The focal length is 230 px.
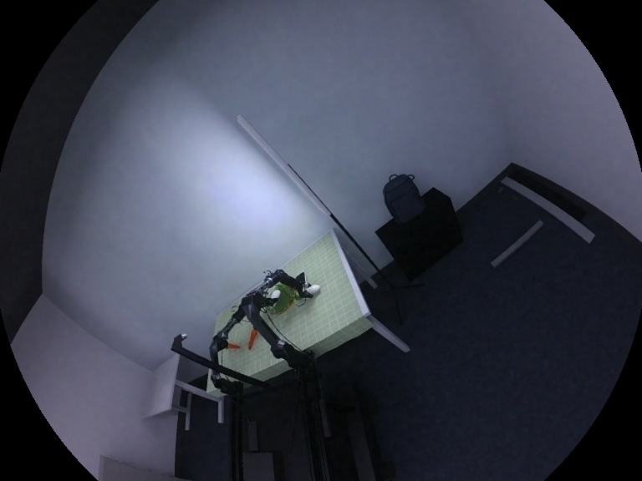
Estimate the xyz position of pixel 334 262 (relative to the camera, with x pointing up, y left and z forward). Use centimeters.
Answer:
(-13.5, -8.4, 137.6)

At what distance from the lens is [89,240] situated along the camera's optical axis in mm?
1271

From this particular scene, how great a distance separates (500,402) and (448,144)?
181.7 cm

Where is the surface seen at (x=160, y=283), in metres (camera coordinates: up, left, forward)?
(-0.387, 1.447, 1.652)

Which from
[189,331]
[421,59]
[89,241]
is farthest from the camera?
[189,331]

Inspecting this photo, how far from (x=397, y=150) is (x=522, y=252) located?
48.53 inches

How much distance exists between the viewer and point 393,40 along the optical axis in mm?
998

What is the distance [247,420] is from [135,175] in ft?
5.68

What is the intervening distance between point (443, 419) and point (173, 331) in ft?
8.59

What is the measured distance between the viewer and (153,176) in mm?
1199

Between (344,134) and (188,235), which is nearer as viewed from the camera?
(344,134)

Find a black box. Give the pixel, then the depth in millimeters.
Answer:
(419, 236), 1543 millimeters

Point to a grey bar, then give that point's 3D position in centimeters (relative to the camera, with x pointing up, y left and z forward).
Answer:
(518, 241), at (-1.0, -150.2, 125.6)

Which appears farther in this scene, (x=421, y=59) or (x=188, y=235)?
(x=188, y=235)

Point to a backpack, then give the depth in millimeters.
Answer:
[409,205], 1440 millimeters

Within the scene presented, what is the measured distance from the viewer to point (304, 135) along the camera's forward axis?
1.28 m

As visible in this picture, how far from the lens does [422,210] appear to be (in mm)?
1471

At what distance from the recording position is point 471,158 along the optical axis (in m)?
1.54

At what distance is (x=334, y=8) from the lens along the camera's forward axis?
0.85 m

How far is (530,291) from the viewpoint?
1.03 meters
